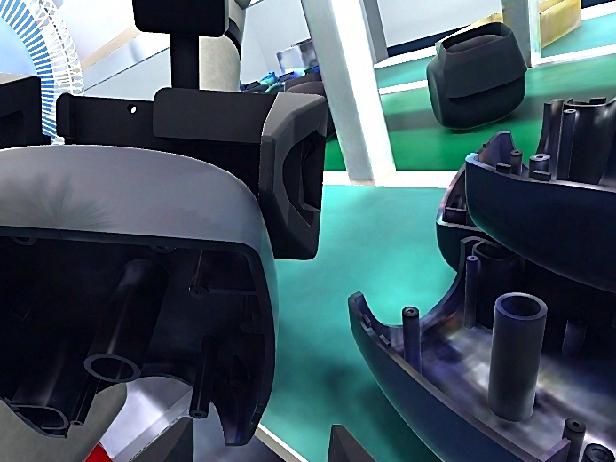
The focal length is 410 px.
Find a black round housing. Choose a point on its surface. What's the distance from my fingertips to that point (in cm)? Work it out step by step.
Where the fingertips would meet: pixel (262, 439), depth ≈ 10.8 cm
Black round housing: pixel (473, 80), depth ≈ 49.2 cm
Forward = object depth - fingertip depth = 49.2 - 10.8 = 38.4 cm
Right of the fingertips ≈ 23.1 cm
Down from the fingertips ≈ -25.8 cm
Distance = √(forward² + right² + down²) = √(38.4² + 23.1² + (-25.8)²) = 51.7 cm
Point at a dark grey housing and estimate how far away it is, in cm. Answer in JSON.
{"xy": [198, 277], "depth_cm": 10.9}
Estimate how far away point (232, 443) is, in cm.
17.8
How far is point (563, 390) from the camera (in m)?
0.190
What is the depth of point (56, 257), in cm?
15.4
